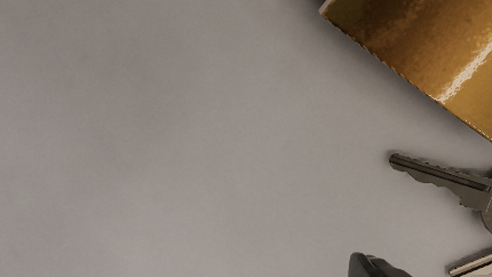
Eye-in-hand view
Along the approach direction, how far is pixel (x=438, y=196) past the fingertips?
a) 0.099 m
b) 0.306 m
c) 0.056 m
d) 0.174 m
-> c
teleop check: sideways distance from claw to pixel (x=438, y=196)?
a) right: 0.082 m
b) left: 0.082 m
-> a
